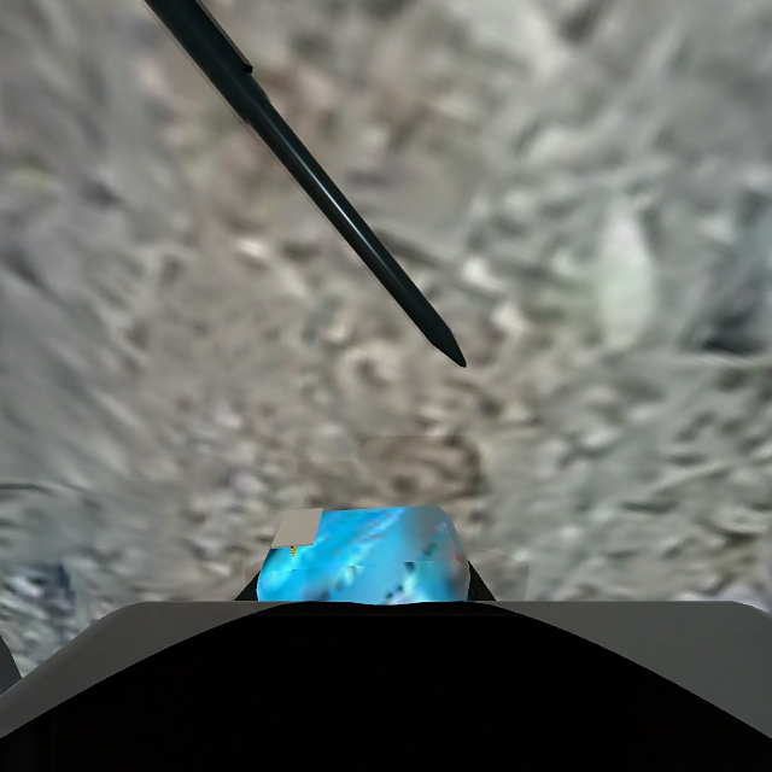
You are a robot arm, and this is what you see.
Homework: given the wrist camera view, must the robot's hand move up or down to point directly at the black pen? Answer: up
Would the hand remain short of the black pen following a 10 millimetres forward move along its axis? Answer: yes
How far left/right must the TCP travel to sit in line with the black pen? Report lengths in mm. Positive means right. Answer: -36
